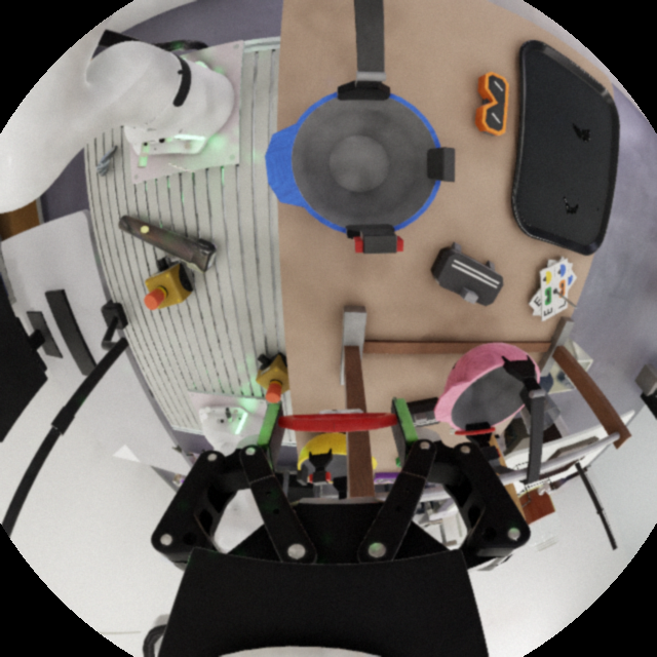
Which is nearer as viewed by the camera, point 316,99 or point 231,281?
point 316,99

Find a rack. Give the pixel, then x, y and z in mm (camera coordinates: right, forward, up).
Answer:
(349, 350), at (32, 400, -34)

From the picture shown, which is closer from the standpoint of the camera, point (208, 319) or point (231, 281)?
point (231, 281)

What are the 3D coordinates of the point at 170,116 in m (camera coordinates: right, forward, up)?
(-0.205, 0.218, 0.275)

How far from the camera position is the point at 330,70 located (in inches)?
8.41

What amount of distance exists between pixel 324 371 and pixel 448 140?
422 millimetres

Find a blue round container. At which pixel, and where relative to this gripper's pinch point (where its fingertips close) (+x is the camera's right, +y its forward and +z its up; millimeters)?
(376, 134), offset (51, 90, 282)

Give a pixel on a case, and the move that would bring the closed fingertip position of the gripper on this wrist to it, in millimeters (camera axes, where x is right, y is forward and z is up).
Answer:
[466, 276], offset (188, 168, 124)

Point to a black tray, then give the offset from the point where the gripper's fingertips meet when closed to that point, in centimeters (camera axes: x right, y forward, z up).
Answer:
(568,217), offset (40.0, 12.3, 24.0)

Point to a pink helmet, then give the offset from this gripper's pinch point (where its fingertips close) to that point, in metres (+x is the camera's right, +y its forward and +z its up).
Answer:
[512,381], offset (0.302, 0.198, -0.038)

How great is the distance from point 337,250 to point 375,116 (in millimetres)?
187

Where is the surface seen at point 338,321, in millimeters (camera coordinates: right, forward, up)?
(15, 416, 11)

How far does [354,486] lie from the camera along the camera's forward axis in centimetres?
22.1

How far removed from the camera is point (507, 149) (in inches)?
9.81

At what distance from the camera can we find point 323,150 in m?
0.262

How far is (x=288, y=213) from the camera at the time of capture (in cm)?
32.5

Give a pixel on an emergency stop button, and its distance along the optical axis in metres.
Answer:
(172,292), 0.459 metres

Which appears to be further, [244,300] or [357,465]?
[244,300]

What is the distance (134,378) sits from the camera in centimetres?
69.8

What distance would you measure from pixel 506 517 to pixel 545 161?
45.5 cm

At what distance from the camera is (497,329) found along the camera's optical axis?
1.364ft

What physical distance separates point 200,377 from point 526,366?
0.740 metres

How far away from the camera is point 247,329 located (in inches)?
22.58
